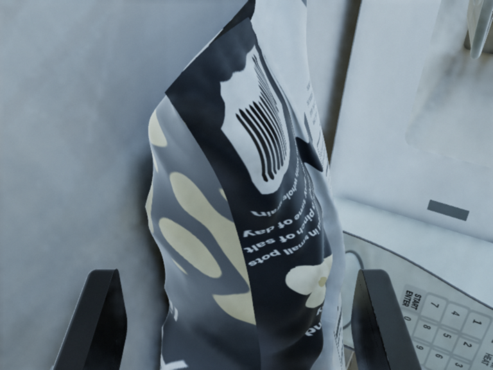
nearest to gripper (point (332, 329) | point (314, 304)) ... point (314, 304)
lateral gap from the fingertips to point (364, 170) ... right 76 millimetres
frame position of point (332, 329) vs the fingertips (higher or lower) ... lower
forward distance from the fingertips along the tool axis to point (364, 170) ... 173 millimetres
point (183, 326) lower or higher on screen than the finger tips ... lower
